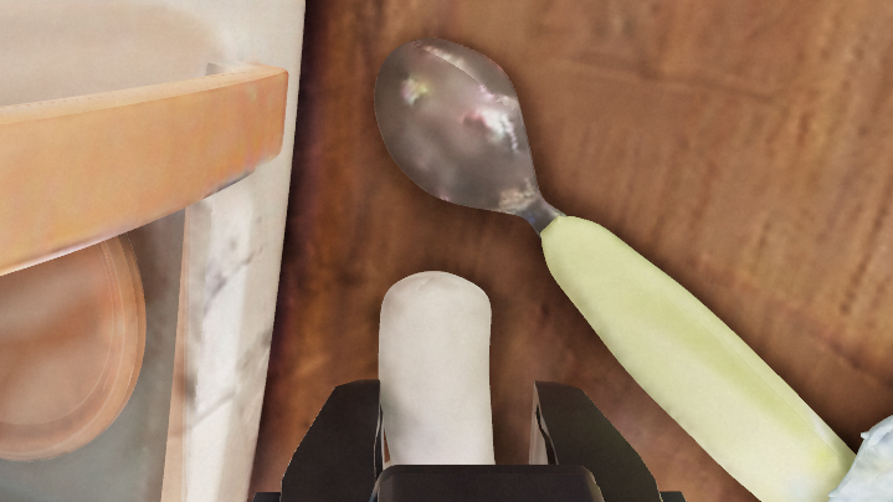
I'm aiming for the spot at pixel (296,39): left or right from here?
left
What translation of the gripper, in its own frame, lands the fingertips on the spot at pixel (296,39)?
left by 3.6 centimetres / up by 7.9 centimetres / forward by 3.1 centimetres
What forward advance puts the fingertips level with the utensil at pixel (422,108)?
1.6 centimetres
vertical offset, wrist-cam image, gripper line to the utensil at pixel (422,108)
up by 6.6 centimetres
